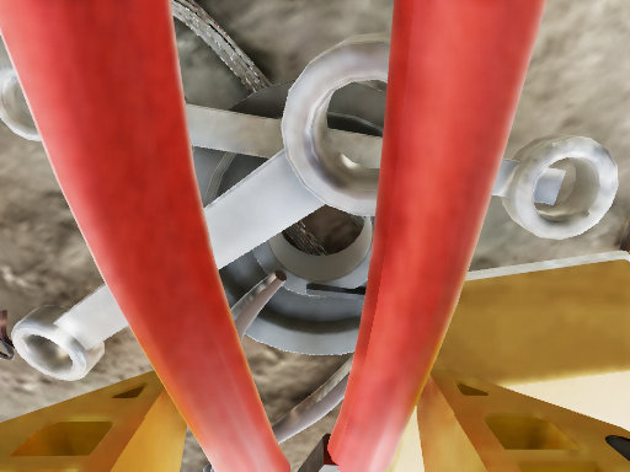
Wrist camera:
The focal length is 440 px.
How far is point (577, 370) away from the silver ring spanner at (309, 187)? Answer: Approx. 108 mm
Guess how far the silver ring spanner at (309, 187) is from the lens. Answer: Approx. 135 mm
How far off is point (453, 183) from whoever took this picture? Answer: Approx. 48 mm
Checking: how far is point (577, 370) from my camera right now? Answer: Approx. 147 mm
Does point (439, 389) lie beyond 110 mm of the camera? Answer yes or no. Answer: No
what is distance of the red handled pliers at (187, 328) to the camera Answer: Approx. 59 mm
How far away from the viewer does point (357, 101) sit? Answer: Approx. 168 mm
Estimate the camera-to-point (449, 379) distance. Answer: Approx. 84 mm
